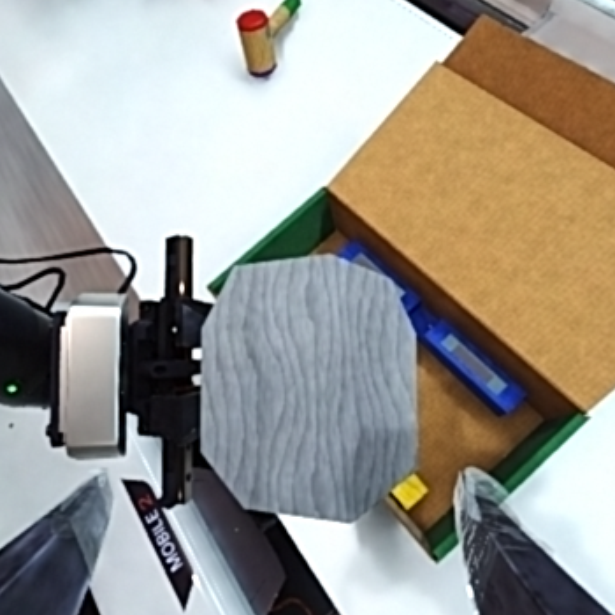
Q: Need depth of the grey block at [297, 345] from the camera. [millimeters]
A: around 142mm
Q: the spot at pixel [571, 74] vs the mallet at [255, 28], which is further away
A: the mallet at [255, 28]
Q: More than 340mm between the camera and the spot at pixel [178, 116]? (Y/N)
A: Y
Q: what is distance of the spot at pixel [148, 50] to the camera
[millimeters]
A: around 698mm
Q: Report the depth value at the spot at pixel [289, 368]. [millimeters]
A: around 141mm
